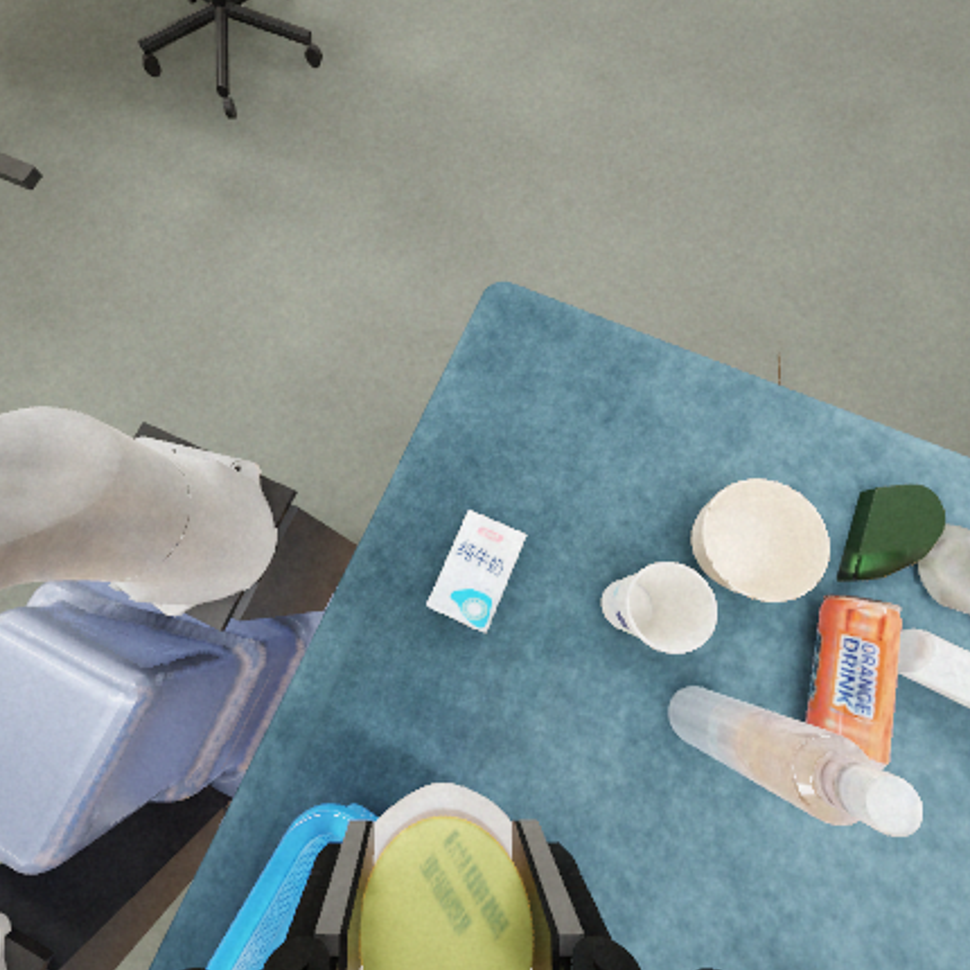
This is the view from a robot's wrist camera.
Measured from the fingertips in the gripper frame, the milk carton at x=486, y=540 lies 5.4 centimetres right, 9.1 centimetres up and 30.1 centimetres forward.
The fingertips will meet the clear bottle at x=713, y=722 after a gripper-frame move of 24.1 centimetres right, 6.6 centimetres down and 24.6 centimetres forward.
